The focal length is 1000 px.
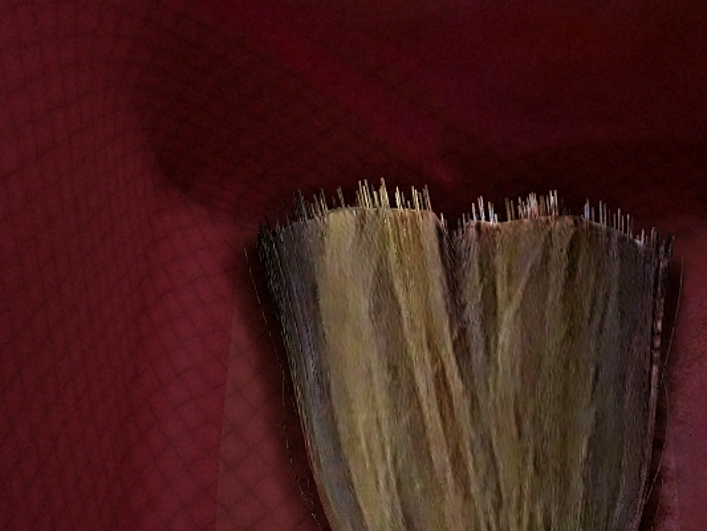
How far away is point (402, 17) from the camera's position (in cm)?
31.6

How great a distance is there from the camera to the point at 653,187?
39.6 cm

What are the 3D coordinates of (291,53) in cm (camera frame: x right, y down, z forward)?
(-2.1, -7.0, 33.1)

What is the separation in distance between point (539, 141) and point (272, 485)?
16.1cm

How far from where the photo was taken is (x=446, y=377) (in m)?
0.352

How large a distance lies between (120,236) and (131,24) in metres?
0.075

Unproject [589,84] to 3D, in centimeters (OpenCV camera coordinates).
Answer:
(8.2, -6.3, 34.6)

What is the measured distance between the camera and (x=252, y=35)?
0.323 metres

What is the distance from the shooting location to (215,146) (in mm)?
381

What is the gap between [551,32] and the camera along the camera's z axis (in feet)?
1.059

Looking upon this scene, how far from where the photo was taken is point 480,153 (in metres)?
0.380

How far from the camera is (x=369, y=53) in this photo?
13.04 inches

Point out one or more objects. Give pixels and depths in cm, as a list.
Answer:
- broom (514, 380): 34.8 cm

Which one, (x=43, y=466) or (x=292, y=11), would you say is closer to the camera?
(x=43, y=466)

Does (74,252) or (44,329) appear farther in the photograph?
(74,252)

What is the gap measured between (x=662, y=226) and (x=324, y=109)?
0.493ft

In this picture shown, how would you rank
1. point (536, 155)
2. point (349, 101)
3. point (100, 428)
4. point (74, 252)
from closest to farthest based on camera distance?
point (74, 252), point (100, 428), point (349, 101), point (536, 155)

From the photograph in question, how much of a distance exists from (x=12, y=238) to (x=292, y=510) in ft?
0.499
